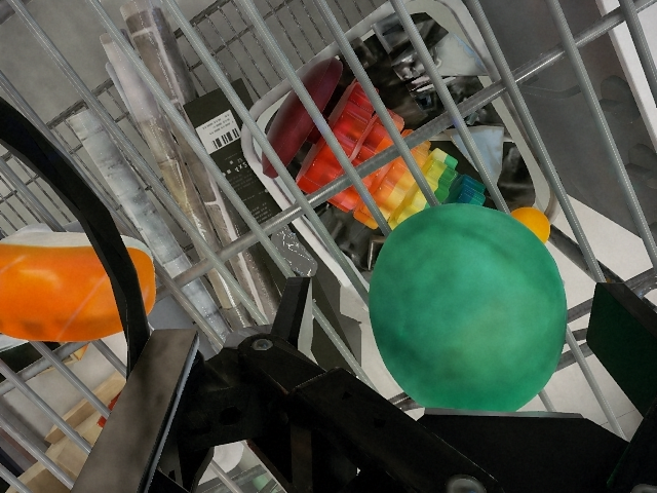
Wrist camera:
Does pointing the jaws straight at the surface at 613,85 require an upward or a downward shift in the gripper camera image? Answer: Shift up.
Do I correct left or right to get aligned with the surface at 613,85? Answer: Right, that's it.
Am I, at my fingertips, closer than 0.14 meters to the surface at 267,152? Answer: Yes.
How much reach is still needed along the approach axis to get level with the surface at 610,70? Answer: About 0.361 meters.
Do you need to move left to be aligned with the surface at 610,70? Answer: No.
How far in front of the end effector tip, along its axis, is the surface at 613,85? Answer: It's 0.348 meters.
